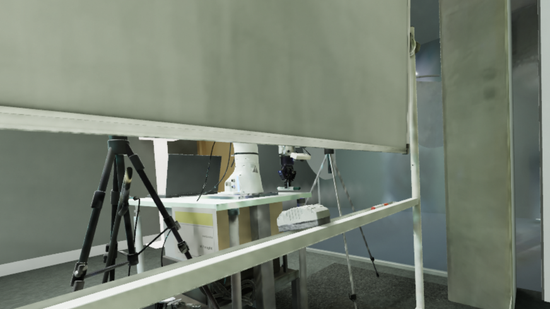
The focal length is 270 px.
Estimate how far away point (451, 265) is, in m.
1.609
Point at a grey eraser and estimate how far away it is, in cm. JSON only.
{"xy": [315, 217], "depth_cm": 63.6}
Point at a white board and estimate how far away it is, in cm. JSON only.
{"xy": [89, 66], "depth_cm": 31.5}
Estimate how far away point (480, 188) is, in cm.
148.6
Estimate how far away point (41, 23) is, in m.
0.283
